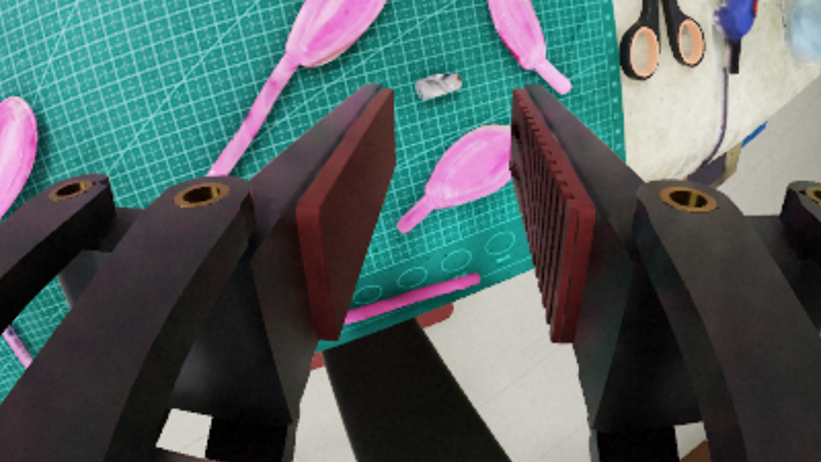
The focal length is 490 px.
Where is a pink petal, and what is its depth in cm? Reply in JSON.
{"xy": [483, 148], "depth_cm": 25.0}
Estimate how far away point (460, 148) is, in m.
0.243
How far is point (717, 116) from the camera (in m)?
0.332
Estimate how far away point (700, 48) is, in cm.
29.1
